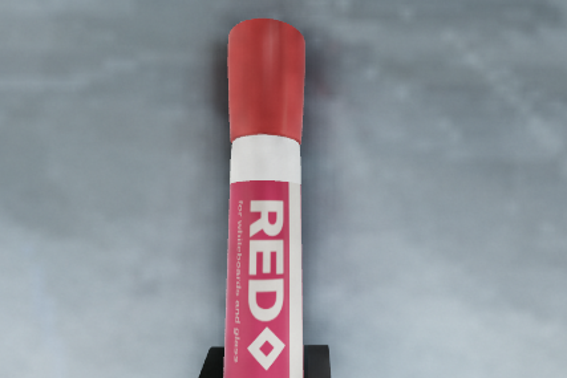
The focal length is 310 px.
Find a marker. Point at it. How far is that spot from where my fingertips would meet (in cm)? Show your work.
Where the fingertips would meet: at (272, 375), depth ≈ 8.2 cm
Marker: at (274, 191), depth ≈ 6.5 cm
Ahead = object depth − fingertip depth = 6.5 − 8.2 = -1.7 cm
Right of the fingertips ≈ 0.2 cm
Down from the fingertips ≈ -4.8 cm
Distance = √(ahead² + right² + down²) = √((-1.7)² + 0.2² + (-4.8)²) = 5.1 cm
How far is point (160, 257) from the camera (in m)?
0.088
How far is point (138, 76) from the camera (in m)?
0.080
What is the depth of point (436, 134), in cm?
8.2
